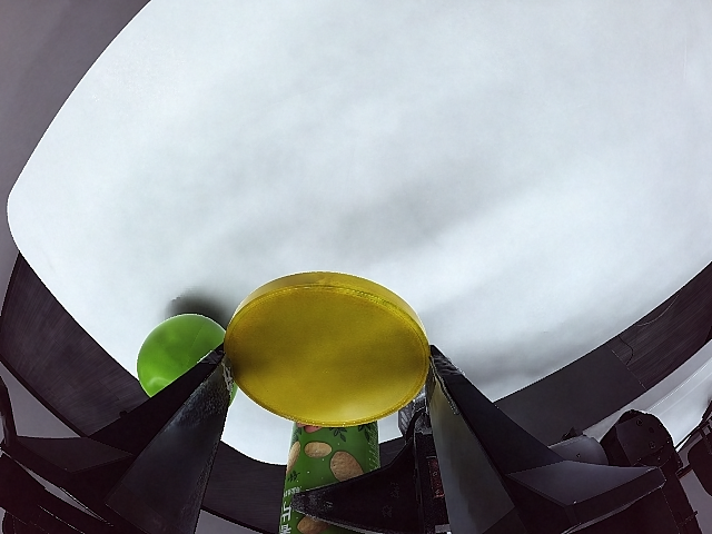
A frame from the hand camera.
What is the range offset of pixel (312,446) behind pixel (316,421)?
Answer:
2.5 inches.
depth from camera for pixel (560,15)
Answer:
4.6 inches.
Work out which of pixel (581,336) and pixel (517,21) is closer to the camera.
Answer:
Pixel (517,21).
